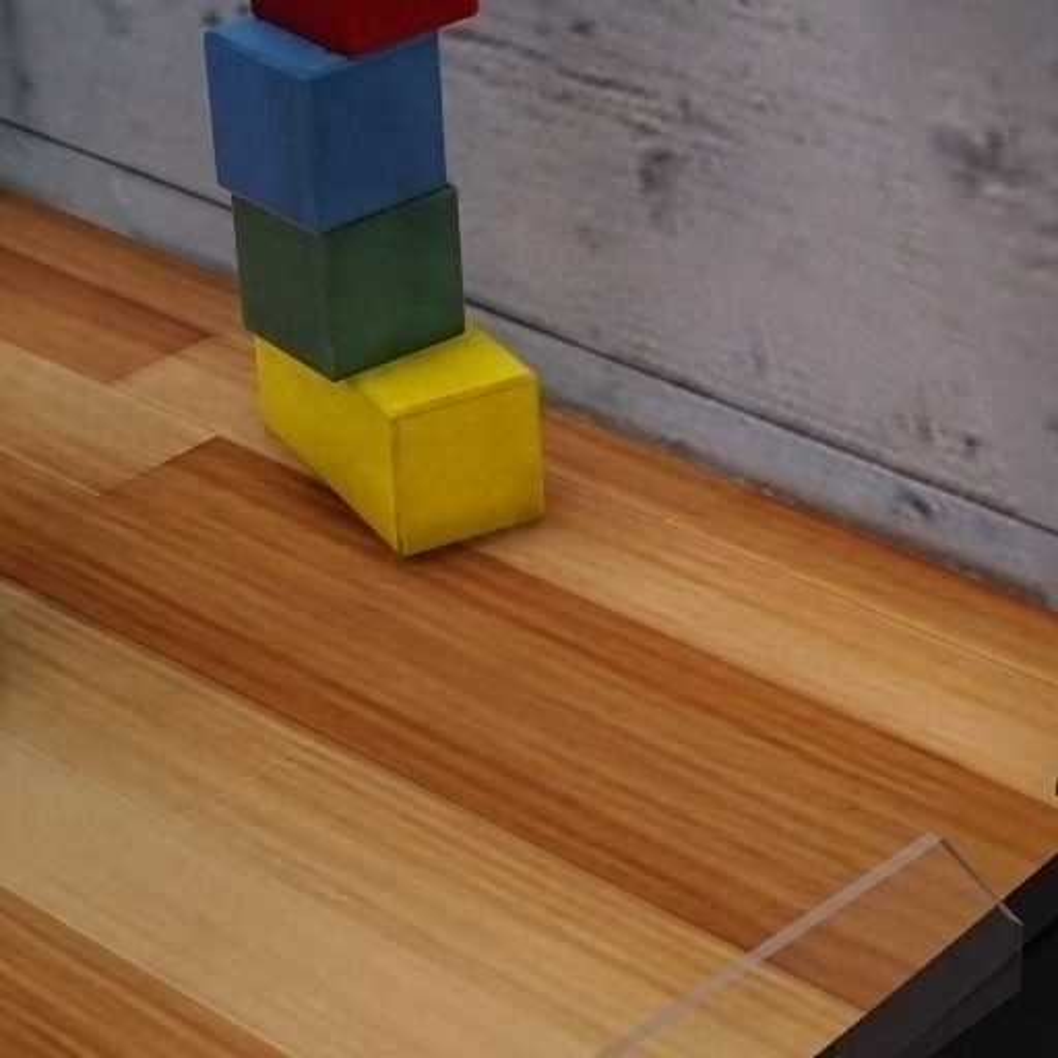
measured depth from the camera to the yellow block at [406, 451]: 606 millimeters
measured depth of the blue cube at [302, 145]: 588 millimeters
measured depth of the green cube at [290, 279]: 611 millimeters
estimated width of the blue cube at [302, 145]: 40 millimeters
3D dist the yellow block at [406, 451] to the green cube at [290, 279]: 36 millimeters
